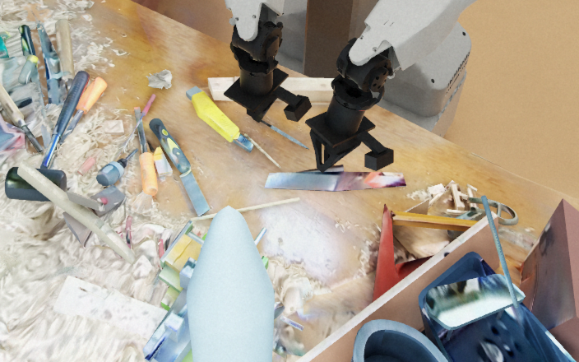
How far into the scene is the dark blue container at (465, 298), counting from the camera?
1.41 m

Guess how far the surface at (53, 53) is from the lens.
1.82 m

Out of the surface at (451, 59) and the surface at (384, 71), which is closer in?
the surface at (384, 71)

From the viewpoint of this shot, is the surface at (259, 285) under 2.7 m away? Yes or no?
yes

Is the gap between the camera and the surface at (74, 152) smaller than 1 m? Yes or no?
no

how far is it the dark blue container at (465, 298) to the surface at (384, 71)
0.36 m

camera to the surface at (542, 233) distance pls
1.52 m

